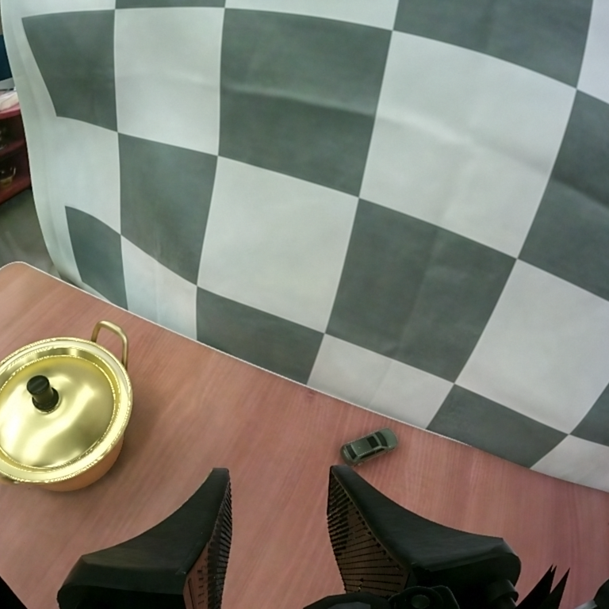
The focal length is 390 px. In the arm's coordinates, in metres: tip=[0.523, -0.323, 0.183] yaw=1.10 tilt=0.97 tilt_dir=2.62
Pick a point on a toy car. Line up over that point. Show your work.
Toy car: at (355, 449)
Spot straight below the gripper: (243, 582)
Gap right in the image ≈ 0.112 m
Gap up in the image ≈ 0.130 m
Image right, in the arm's axes = (cos(yaw), sin(yaw)) = (cos(1.10), sin(1.10)) = (0.454, 0.891)
Image up, in the arm's axes = (-sin(yaw), cos(yaw)) = (-0.891, 0.454)
Move = gap right × image right + gap up × image up = 0.112 × (0.454, 0.891) + 0.130 × (-0.891, 0.454) = (-0.065, 0.159) m
New position = tip + move = (0.523, -0.323) + (-0.065, 0.159) = (0.458, -0.164) m
Distance to move = √((-0.065)² + 0.159²) = 0.172 m
Lined up before the move (within 0.02 m)? 0.172 ≥ 0.02, so no
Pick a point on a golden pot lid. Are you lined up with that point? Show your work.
Golden pot lid: at (28, 419)
Spot straight below the gripper: (243, 582)
Gap right in the image ≈ -0.204 m
Gap up in the image ≈ 0.110 m
Image right, in the arm's axes = (cos(yaw), sin(yaw)) = (cos(1.10), sin(1.10)) = (0.454, 0.891)
Image up, in the arm's axes = (-sin(yaw), cos(yaw)) = (-0.891, 0.454)
Move = gap right × image right + gap up × image up = -0.204 × (0.454, 0.891) + 0.110 × (-0.891, 0.454) = (-0.191, -0.132) m
New position = tip + move = (0.523, -0.323) + (-0.191, -0.132) = (0.332, -0.455) m
Distance to move = √((-0.191)² + (-0.132)²) = 0.232 m
Lined up (within 0.02 m)? 0.232 ≥ 0.02, so no
